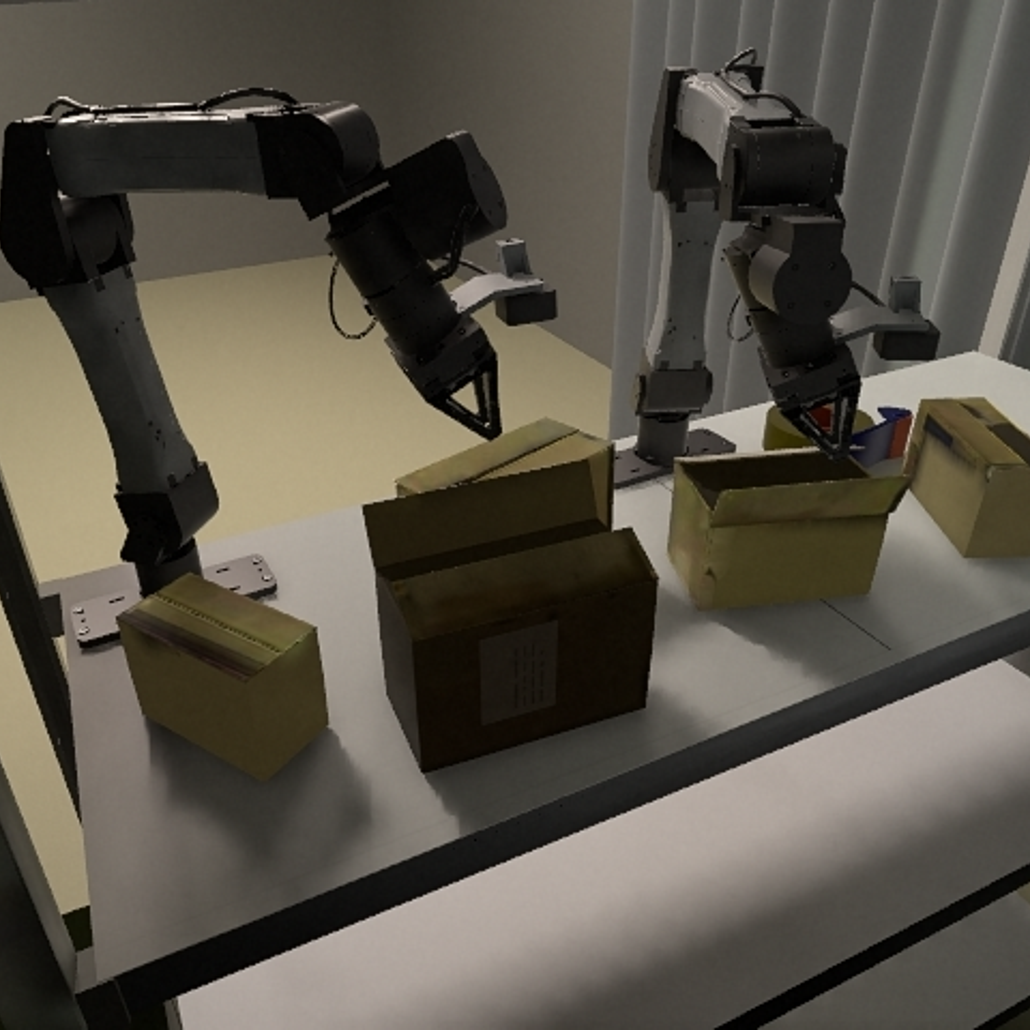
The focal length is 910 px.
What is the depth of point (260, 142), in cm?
62.8
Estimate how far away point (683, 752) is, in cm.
74.7
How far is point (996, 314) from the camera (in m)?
1.417
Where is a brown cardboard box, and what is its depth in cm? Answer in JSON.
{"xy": [526, 601], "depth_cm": 68.2}
